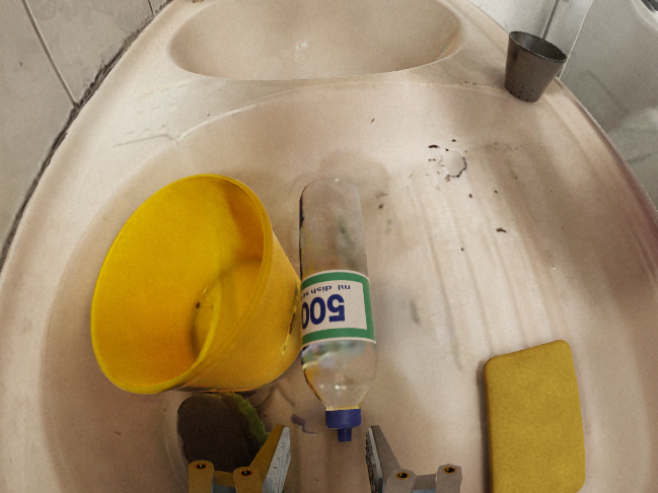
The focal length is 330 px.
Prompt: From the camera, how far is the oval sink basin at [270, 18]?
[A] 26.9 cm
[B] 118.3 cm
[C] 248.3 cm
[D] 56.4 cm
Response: [D]

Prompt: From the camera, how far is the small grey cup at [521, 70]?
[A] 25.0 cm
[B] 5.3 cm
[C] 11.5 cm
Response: [A]

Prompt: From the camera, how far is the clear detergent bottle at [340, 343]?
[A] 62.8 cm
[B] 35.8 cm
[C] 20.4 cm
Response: [C]

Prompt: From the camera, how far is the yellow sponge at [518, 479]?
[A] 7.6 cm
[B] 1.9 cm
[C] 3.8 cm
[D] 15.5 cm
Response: [D]

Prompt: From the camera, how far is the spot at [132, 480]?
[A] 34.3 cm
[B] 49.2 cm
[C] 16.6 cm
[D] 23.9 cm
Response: [C]

